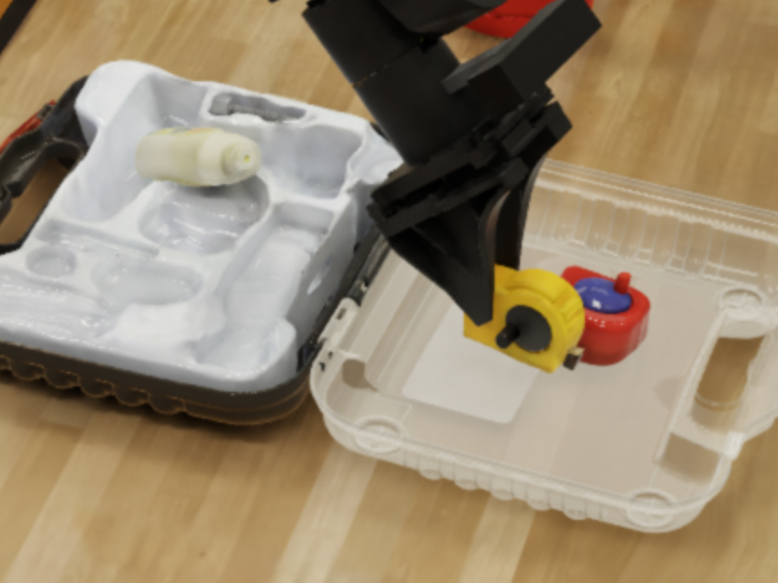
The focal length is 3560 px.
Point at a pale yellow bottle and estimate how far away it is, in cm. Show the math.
Pixel: (163, 152)
Endpoints: (135, 156), (261, 156)
Span in pixels = 261 − 135 = 126 px
Real span ≈ 7.8 cm
Distance = focal length × real span ÷ span in pixels = 3560 × 7.8 ÷ 126 = 220.4 cm
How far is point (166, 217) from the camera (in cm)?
210.0
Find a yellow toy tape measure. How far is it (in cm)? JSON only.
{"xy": [549, 325], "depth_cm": 197.8}
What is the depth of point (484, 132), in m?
1.939
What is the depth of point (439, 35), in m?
1.931
